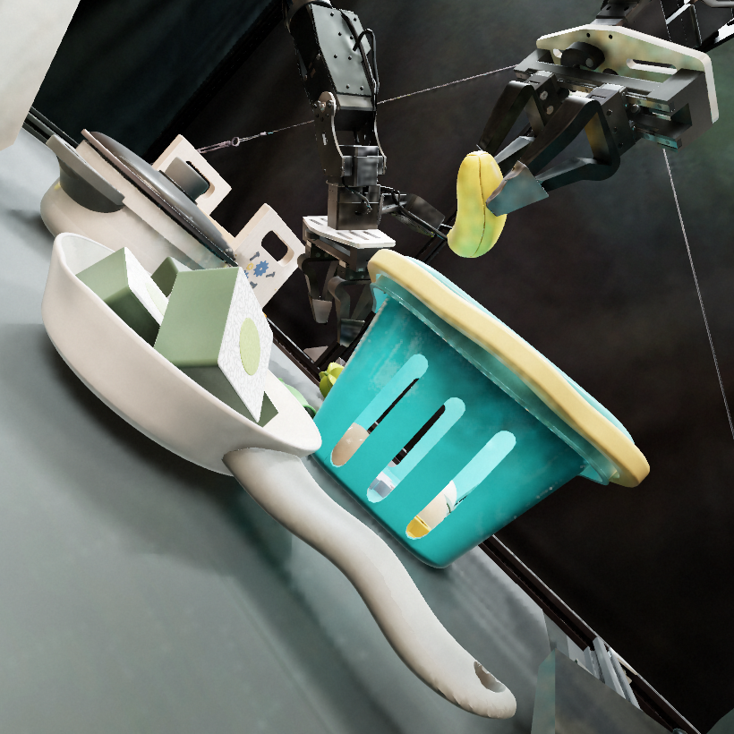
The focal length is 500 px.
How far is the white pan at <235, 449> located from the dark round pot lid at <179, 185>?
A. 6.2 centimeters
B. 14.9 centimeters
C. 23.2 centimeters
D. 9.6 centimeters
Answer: C. 23.2 centimeters
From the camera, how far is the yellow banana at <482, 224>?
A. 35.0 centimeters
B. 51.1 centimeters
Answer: A. 35.0 centimeters
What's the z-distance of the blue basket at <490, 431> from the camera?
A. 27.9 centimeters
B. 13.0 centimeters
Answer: A. 27.9 centimeters
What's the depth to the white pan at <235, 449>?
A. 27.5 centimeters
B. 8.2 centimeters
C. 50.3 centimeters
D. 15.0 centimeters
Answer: D. 15.0 centimeters
